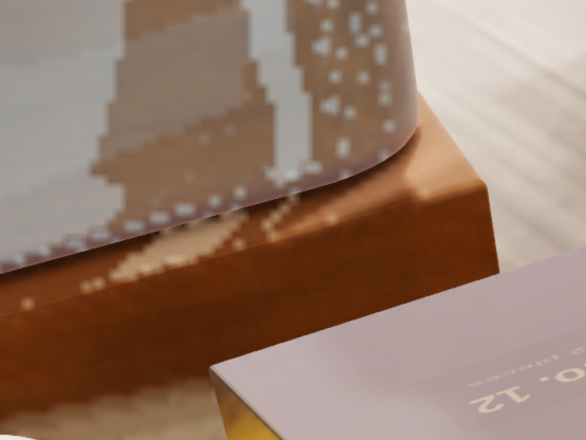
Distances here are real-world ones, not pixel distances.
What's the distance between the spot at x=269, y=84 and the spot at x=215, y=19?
26 mm
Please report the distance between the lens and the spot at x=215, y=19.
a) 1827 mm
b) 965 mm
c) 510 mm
b)
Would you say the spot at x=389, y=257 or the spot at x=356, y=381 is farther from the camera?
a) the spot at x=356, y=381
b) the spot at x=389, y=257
b)
